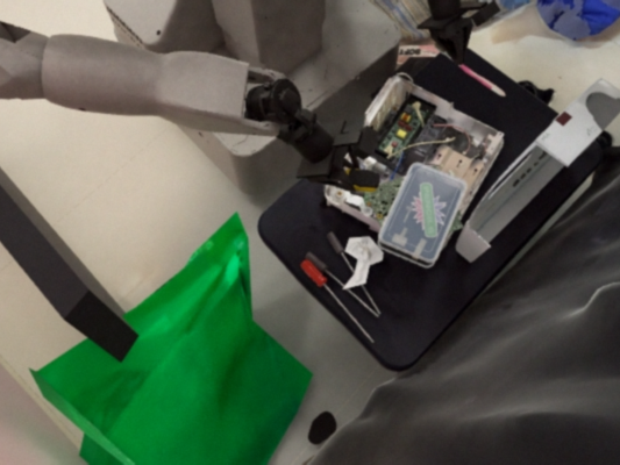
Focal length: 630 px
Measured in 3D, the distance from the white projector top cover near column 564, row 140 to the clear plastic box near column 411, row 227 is 0.28 m.
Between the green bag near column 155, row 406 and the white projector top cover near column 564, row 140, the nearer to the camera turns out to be the white projector top cover.
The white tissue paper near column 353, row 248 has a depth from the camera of 1.20 m.
